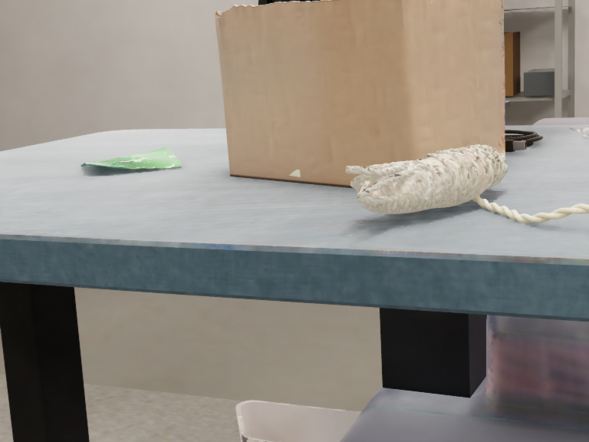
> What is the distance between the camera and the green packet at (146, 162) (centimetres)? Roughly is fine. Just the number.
99
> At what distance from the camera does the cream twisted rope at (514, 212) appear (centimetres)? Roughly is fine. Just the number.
64
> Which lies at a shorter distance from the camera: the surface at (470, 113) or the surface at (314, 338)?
surface at (470, 113)
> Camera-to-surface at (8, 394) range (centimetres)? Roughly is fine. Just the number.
109
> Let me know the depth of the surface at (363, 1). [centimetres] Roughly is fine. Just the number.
74
